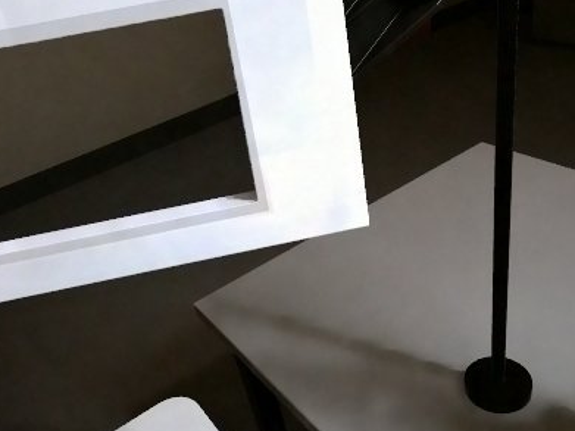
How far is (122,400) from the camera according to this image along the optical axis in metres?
1.300

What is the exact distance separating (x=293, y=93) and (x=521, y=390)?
0.499 meters

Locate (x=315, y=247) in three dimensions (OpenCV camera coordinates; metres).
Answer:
(0.044, 0.051, 0.904)

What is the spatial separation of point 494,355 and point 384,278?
244mm

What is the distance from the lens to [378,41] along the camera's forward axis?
0.843 ft

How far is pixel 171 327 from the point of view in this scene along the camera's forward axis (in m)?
1.491

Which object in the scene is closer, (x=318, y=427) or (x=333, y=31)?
(x=333, y=31)

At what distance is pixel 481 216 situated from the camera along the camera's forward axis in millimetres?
892

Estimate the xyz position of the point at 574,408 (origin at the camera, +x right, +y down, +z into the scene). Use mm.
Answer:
(293, 197, 575)

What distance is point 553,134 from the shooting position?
1.996 m

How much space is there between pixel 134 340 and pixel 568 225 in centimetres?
107.4

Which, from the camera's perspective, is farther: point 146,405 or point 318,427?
point 146,405

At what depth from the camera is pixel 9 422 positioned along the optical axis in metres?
1.307

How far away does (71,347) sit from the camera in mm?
1496

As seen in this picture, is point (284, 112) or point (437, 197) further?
point (437, 197)

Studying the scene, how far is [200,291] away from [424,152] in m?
0.972

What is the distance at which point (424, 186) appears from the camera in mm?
1004
